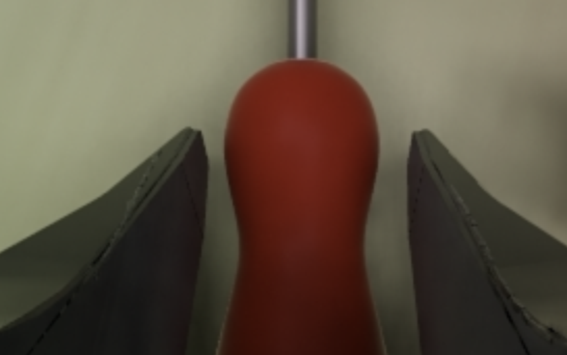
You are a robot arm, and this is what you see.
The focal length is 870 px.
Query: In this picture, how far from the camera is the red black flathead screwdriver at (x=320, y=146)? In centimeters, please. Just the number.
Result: 13.4
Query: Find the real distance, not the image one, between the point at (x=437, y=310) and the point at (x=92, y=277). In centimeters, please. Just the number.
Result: 5.0
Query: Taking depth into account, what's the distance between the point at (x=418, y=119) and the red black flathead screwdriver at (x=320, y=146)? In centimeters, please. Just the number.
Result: 3.3
